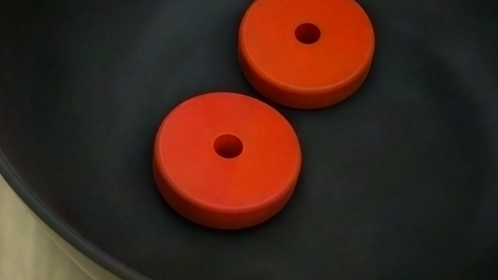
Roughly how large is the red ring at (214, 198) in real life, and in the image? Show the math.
True size ~ 3.6 cm
Opposite edges: (155, 143), (297, 178)
Size in pixels = sqrt((297 - 155)**2 + (178 - 143)**2) = 146 px
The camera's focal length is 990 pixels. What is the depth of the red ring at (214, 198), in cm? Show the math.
Distance = focal length * true size / size in pixels = 990 * 3.6 / 146 = 24.4 cm
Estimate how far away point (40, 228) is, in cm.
25.1
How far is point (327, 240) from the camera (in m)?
0.244
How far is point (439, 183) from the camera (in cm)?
25.3
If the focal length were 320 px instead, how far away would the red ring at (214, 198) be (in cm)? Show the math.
Distance = focal length * true size / size in pixels = 320 * 3.6 / 146 = 7.9 cm
